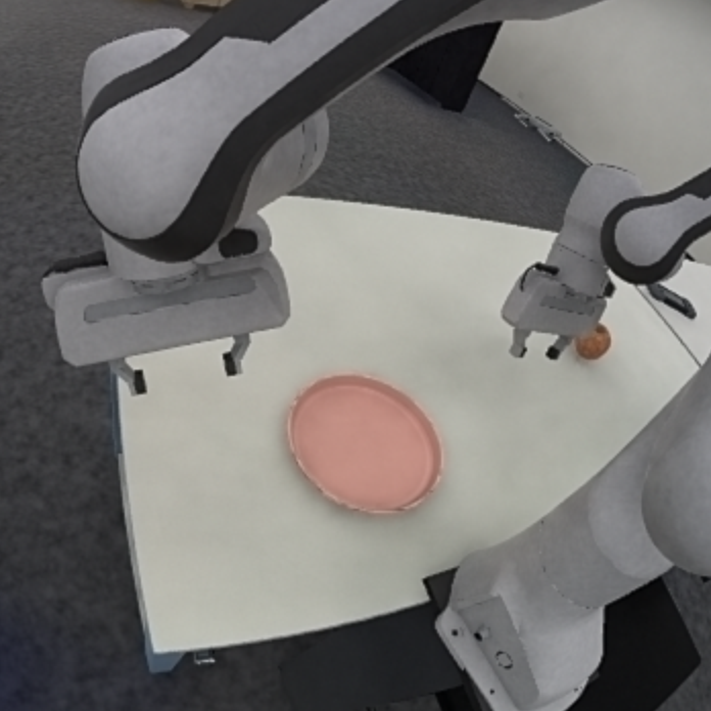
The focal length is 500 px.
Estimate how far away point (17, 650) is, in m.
0.850
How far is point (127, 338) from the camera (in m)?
0.395
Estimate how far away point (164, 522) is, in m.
0.467
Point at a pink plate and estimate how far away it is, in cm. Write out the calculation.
Pixel: (344, 458)
Endpoints: (306, 386), (422, 502)
Span in pixels = √((422 − 306)² + (502 − 386)²) = 164 px
True span ≈ 20.0 cm
Depth = focal length × true span ÷ span in pixels = 500 × 20.0 ÷ 164 = 61.0 cm
